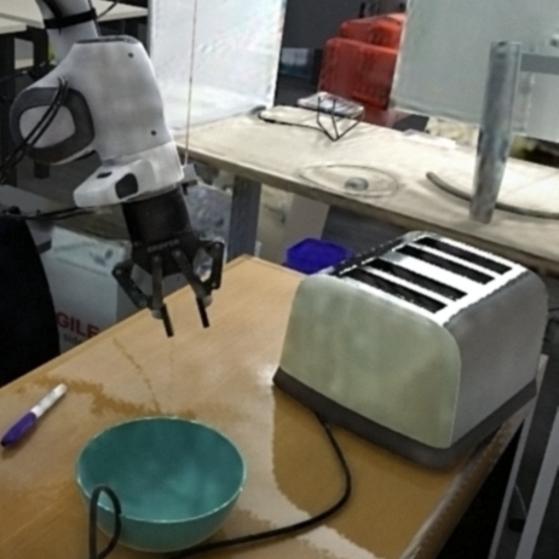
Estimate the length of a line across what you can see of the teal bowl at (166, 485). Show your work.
Real size ≈ 16.7 cm
Edges: (78, 484), (243, 484)
Size in the image = 243 - 78 = 165 px
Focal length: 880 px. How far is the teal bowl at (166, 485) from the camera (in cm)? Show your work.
Depth = focal length · real size / size in the image = 880 · 16.7 / 165 = 89.1 cm
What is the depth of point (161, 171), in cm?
99.4
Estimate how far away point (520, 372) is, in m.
1.149
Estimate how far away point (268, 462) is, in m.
1.023
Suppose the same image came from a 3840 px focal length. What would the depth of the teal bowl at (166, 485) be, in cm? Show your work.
Depth = focal length · real size / size in the image = 3840 · 16.7 / 165 = 388.7 cm
